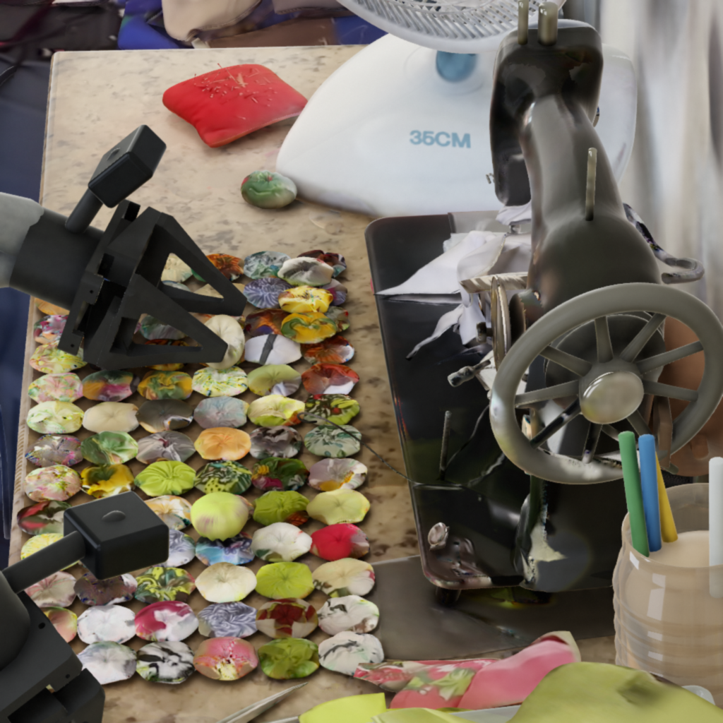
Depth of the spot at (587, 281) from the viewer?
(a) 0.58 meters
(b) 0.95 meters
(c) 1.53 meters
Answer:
c
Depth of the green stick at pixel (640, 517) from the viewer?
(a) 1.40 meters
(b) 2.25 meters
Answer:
a
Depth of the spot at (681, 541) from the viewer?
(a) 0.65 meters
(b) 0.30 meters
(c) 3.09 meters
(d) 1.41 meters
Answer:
d
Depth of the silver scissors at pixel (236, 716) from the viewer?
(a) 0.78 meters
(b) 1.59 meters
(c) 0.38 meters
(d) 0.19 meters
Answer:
b
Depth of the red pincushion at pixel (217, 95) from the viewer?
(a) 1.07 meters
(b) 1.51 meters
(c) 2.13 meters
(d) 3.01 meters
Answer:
c
